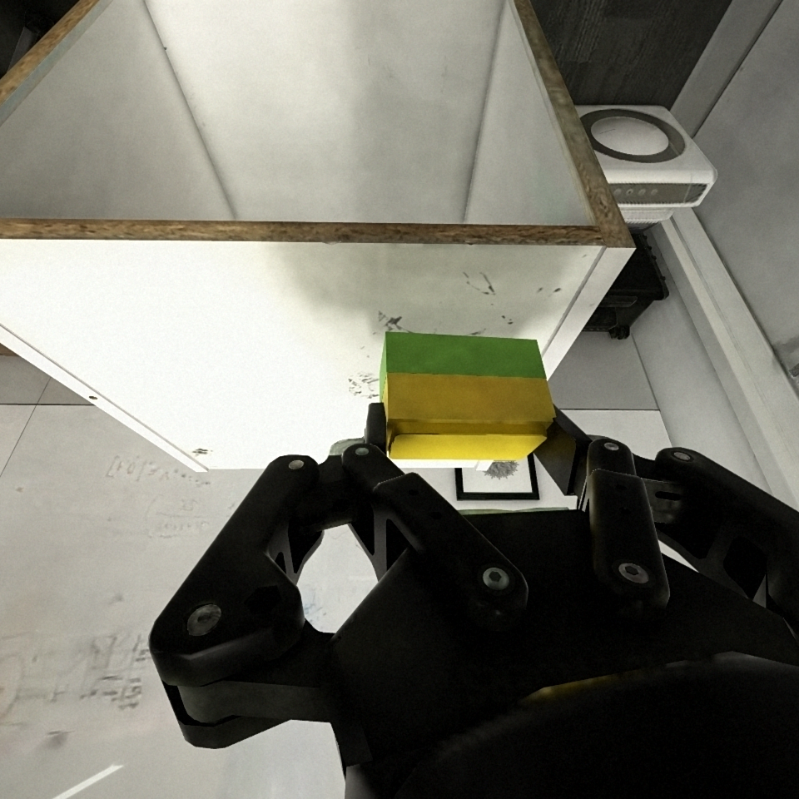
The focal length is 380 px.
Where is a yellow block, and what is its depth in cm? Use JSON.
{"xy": [449, 408], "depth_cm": 13.9}
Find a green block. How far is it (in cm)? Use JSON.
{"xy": [449, 349], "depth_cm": 15.2}
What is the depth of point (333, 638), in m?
0.068
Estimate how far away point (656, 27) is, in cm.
115.9
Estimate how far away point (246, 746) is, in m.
0.908
